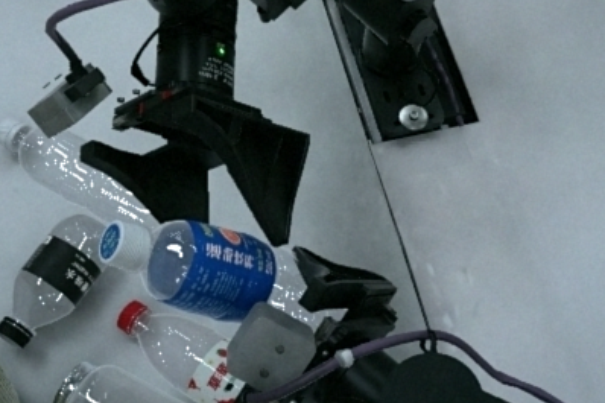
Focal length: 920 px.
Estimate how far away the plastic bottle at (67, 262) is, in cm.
84.4
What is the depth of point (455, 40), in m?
1.084
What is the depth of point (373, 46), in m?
0.995
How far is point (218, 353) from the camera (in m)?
0.836
